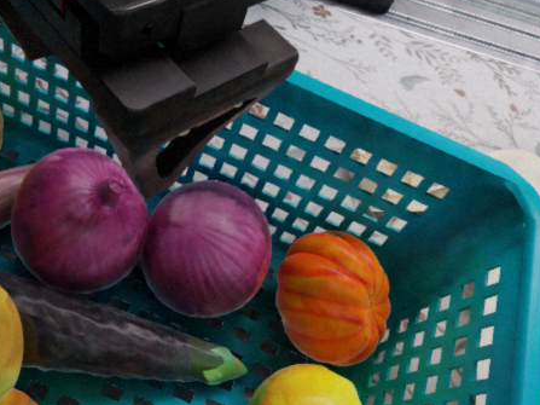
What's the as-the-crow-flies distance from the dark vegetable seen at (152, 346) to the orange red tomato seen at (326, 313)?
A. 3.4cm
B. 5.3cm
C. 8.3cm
C
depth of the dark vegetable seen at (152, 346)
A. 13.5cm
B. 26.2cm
B
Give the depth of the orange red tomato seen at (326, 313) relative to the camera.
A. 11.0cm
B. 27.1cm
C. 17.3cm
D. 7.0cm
B
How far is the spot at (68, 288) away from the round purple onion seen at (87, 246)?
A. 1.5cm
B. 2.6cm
B
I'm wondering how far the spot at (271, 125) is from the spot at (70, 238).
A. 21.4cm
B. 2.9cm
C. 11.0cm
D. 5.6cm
C
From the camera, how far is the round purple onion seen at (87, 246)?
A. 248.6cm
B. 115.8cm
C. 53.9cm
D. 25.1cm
D
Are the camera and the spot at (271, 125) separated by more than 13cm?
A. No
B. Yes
B
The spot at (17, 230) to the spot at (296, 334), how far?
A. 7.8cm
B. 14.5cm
B
